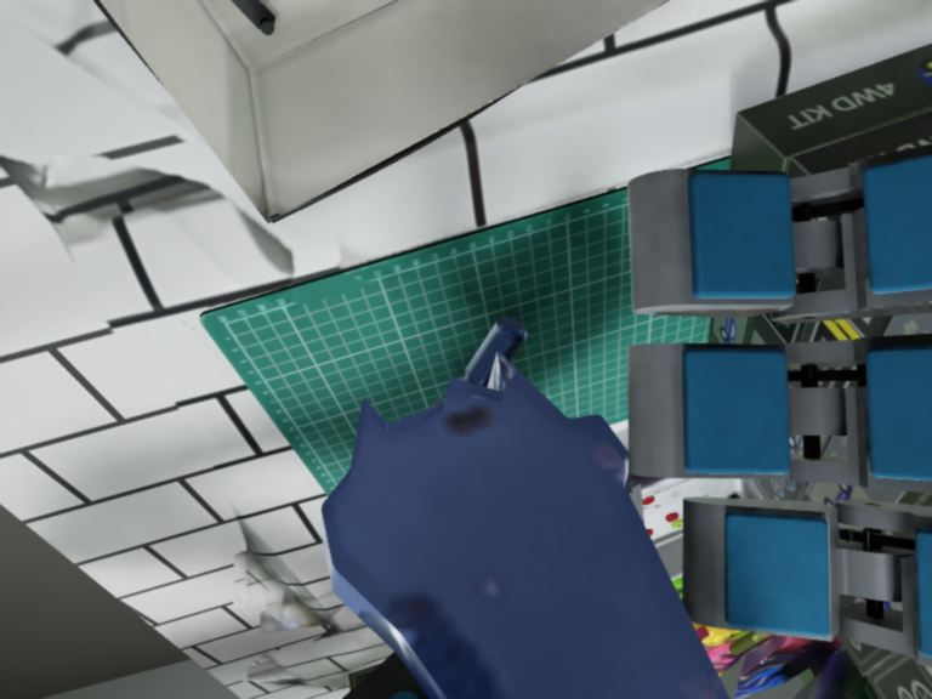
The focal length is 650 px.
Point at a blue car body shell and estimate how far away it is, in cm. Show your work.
Location: (558, 551)
Edge pixels: (365, 623), (637, 510)
Size in the image = √((637 - 365)² + (623 - 510)²) = 295 px
Physical size ≈ 6.7 cm
Depth = focal length · physical size / size in the image = 650 · 6.7 / 295 = 14.8 cm
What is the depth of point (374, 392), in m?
0.39
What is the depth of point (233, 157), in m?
0.25
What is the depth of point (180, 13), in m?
0.23
